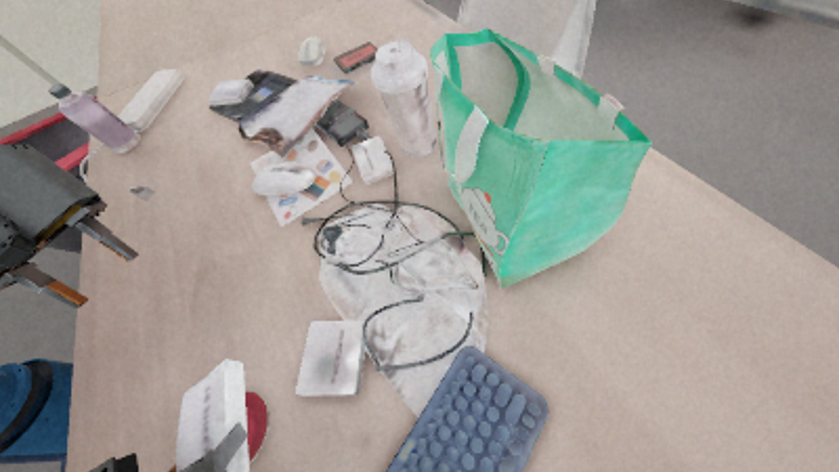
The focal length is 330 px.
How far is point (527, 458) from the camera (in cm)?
36.3
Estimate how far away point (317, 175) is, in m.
0.669
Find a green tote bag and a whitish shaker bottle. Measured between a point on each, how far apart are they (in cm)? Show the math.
Green tote bag: at (525, 110), depth ~ 53.6 cm
Whitish shaker bottle: at (410, 118), depth ~ 57.0 cm
Difference across the image ~ 19.0 cm
Depth difference = 57.0 - 53.6 = 3.4 cm
Straight-line distance = sqrt(difference across the image**2 + depth difference**2) = sqrt(19.0**2 + 3.4**2) = 19.3 cm
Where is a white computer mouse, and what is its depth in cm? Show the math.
Position in the image: (298, 177)
Opposite edges: (253, 178), (314, 178)
Apparent size = 314 - 253 = 61 px
True size ~ 11.7 cm
Depth = focal length * true size / apparent size = 330 * 11.7 / 61 = 63.3 cm
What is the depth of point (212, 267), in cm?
58.1
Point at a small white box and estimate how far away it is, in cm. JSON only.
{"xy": [368, 162], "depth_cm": 64.3}
